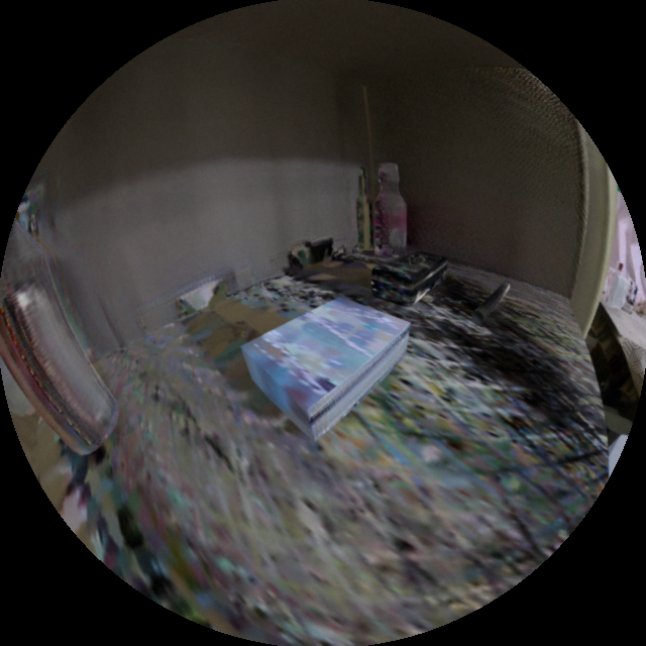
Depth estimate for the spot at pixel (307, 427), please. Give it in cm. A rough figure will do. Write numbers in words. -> Seven centimetres
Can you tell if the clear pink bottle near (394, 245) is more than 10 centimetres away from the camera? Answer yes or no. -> Yes
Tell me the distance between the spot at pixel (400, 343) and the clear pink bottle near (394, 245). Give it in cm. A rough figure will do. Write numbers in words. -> Twenty-one centimetres
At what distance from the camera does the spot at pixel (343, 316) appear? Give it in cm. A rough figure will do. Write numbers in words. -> Eleven centimetres
